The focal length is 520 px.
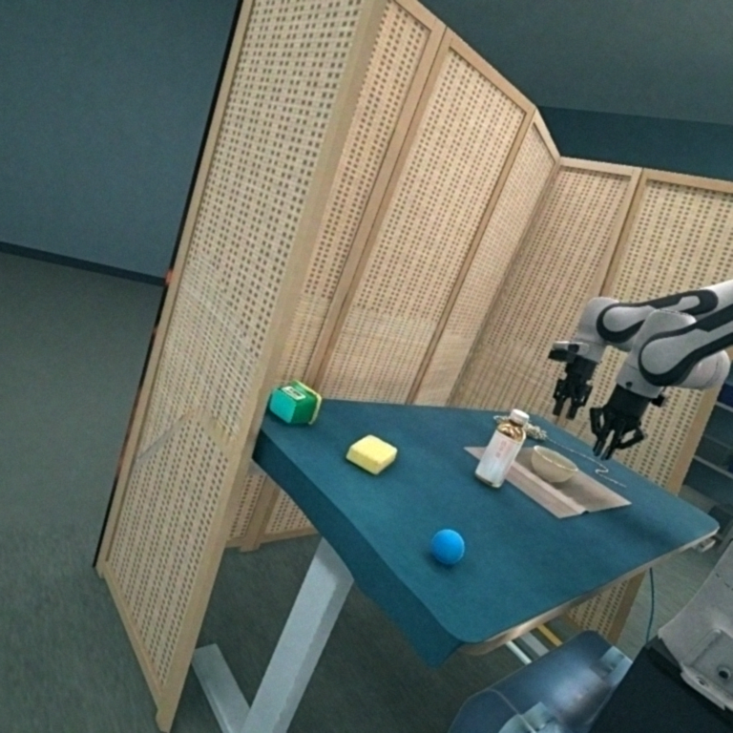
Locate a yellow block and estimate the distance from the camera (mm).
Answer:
(369,456), 1001 mm

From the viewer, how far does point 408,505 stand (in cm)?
94.4

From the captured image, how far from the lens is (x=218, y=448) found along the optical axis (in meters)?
1.055

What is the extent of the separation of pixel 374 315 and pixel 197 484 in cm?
82.0

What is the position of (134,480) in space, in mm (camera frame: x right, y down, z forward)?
(-607, 298, 1356)

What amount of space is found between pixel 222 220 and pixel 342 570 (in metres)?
0.758

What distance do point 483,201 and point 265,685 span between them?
60.77 inches

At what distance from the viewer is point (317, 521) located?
0.876 meters

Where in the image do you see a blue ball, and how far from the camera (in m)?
(449, 546), 0.784 m

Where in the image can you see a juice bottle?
(507,432)

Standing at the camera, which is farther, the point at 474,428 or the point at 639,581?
the point at 639,581

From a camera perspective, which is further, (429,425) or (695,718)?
(429,425)

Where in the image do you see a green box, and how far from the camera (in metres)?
(294, 399), 1.069 metres

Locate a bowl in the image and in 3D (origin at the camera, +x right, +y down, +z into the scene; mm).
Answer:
(552, 472), at (473, 271, 1323)

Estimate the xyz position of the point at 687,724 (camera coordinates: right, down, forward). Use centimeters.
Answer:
(46.7, 52.1, 75.6)

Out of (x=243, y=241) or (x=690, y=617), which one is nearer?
(x=690, y=617)

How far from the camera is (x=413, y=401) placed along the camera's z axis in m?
2.022

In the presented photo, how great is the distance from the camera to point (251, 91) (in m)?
1.073

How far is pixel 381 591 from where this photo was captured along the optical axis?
0.752 metres

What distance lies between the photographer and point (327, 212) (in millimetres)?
1434

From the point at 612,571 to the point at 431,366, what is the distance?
1135 mm

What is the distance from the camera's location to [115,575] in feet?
4.586
